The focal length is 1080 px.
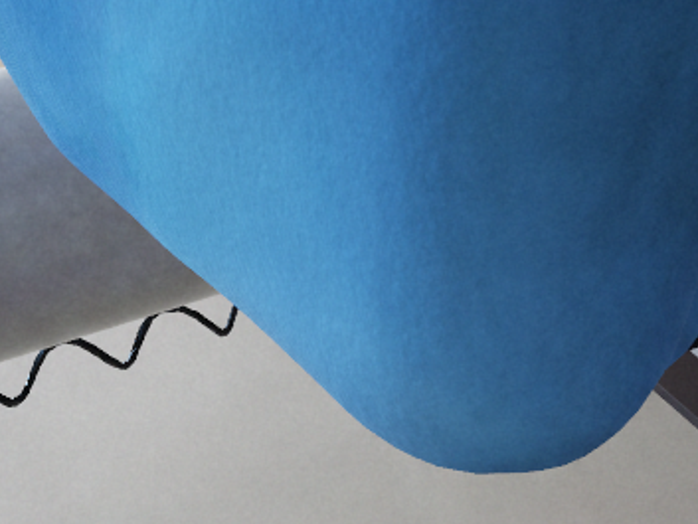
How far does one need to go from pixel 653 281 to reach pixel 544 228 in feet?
0.037

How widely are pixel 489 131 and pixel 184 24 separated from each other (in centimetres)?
3.6

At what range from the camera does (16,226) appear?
61.3 centimetres

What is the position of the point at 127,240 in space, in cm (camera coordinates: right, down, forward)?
(-13.1, -1.3, 64.7)

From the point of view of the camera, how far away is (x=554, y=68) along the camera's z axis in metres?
0.078

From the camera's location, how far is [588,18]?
0.076 meters

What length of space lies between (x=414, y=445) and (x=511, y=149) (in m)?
0.038

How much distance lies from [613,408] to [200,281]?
61.3 cm

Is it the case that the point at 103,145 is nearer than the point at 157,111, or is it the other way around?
the point at 157,111

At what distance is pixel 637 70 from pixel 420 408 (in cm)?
3.9

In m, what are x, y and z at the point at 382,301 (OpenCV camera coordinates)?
(0.003, 0.004, 0.097)

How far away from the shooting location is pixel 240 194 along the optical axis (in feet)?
0.364

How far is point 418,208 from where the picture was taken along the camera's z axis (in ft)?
0.292

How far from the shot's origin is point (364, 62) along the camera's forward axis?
0.086 m

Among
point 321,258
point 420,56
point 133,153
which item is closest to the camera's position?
point 420,56

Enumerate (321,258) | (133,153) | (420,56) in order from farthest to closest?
(133,153) → (321,258) → (420,56)

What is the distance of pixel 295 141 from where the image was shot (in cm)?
9.8

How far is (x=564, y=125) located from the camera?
3.16 inches

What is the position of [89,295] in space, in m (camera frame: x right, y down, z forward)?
(-0.154, 0.020, 0.653)

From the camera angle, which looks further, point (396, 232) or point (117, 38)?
point (117, 38)

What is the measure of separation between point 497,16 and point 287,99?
2.5cm

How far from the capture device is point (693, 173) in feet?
0.274
